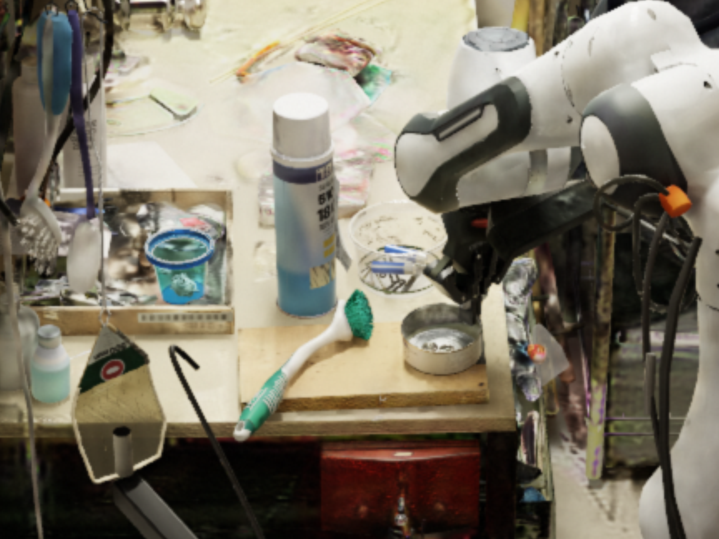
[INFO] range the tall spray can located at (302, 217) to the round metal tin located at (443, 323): 0.19 m
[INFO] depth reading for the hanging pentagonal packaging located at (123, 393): 2.78 m
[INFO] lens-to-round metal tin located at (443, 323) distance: 2.89 m
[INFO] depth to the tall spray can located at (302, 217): 2.89 m
